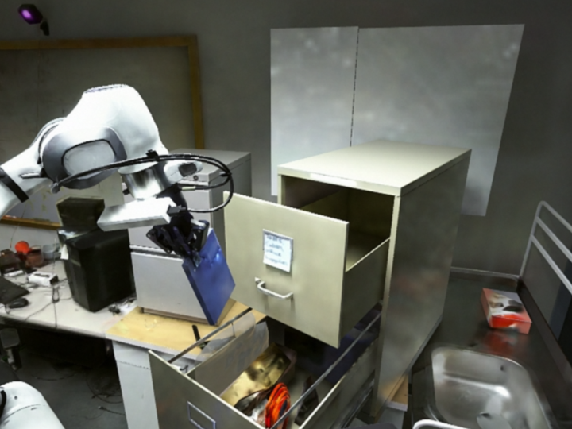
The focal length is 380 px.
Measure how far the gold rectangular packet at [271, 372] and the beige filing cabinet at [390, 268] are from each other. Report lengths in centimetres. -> About 43 cm, straight-line.
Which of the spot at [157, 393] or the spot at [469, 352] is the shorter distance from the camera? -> Looks like the spot at [157, 393].
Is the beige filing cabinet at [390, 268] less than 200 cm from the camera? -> yes
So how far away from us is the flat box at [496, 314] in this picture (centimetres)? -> Maybe 167 cm.
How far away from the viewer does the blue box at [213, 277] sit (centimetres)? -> Approximately 81 cm.
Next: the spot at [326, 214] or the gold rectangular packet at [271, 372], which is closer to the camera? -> The gold rectangular packet at [271, 372], it seems.
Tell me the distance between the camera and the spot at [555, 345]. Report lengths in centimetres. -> It's about 150 cm away.
